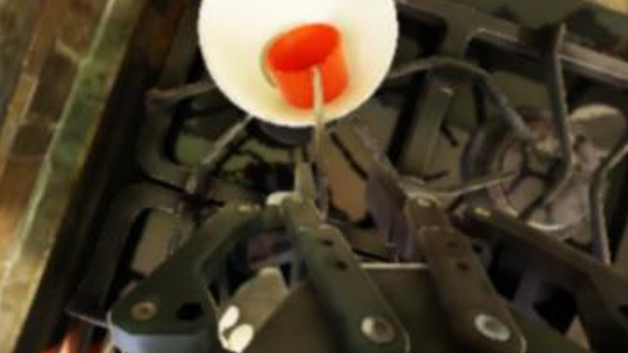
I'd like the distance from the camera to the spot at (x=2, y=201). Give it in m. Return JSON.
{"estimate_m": 0.254}
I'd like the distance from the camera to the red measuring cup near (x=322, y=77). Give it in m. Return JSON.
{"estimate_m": 0.213}
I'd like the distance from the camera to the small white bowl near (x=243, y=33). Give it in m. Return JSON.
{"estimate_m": 0.234}
